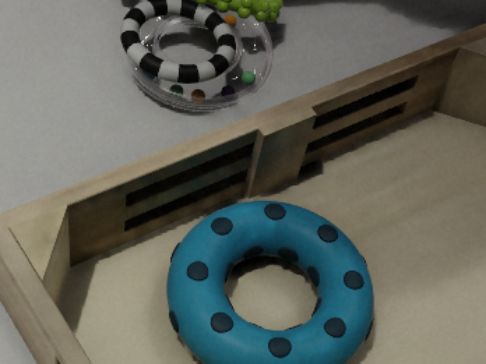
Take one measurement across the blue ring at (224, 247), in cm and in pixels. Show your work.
Real size ≈ 9.5 cm
Edge pixels: (166, 295), (374, 295)
Apparent size = 374 − 166 = 208 px
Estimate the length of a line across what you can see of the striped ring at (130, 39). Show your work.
Real size ≈ 6.0 cm
Edge pixels: (121, 40), (235, 40)
Apparent size = 235 − 121 = 114 px
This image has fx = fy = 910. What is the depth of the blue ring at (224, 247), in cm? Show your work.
Distance from the camera = focal length × real size ÷ apparent size = 910 × 9.5 ÷ 208 = 41.6 cm
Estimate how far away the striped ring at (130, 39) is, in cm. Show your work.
Distance from the camera = focal length × real size ÷ apparent size = 910 × 6.0 ÷ 114 = 47.9 cm
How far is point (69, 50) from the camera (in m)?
0.498
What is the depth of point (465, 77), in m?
0.501
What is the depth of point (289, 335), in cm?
40.0
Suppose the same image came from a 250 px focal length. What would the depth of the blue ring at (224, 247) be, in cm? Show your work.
Distance from the camera = focal length × real size ÷ apparent size = 250 × 9.5 ÷ 208 = 11.4 cm
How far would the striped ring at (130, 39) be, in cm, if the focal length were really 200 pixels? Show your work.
Distance from the camera = focal length × real size ÷ apparent size = 200 × 6.0 ÷ 114 = 10.5 cm
